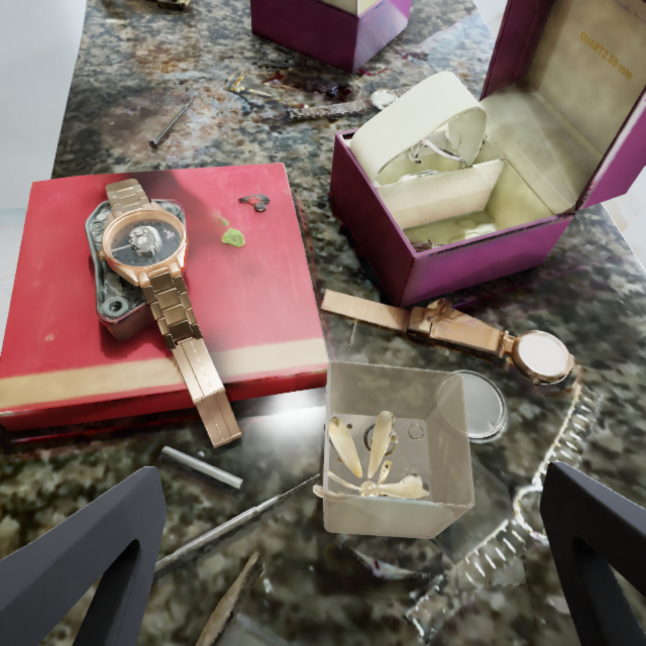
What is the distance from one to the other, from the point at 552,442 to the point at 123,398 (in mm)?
220

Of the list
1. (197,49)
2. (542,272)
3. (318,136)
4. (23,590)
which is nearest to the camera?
(23,590)

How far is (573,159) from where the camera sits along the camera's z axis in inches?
11.81

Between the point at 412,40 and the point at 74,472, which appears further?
the point at 412,40

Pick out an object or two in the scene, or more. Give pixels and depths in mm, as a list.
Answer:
- gold flower brooch (420, 491): 225 mm
- rose gold link watch (133, 234): 254 mm
- thin metal rod (189, 462): 239 mm

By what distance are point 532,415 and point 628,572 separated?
0.204 metres

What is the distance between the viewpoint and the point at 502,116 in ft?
1.075

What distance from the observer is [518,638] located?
8.38 inches

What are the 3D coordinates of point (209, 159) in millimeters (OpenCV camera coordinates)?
(-84, -120, 367)

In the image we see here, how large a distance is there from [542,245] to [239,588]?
0.836ft

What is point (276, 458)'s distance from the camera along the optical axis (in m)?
0.248

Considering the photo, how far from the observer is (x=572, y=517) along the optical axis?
95mm

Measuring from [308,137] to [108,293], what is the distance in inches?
8.46

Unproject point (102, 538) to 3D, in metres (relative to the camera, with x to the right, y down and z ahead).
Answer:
(-0.037, 0.036, 0.084)

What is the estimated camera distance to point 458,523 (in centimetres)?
23.7

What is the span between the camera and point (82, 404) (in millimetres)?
234

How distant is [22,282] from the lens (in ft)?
0.884

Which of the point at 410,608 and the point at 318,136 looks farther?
the point at 318,136
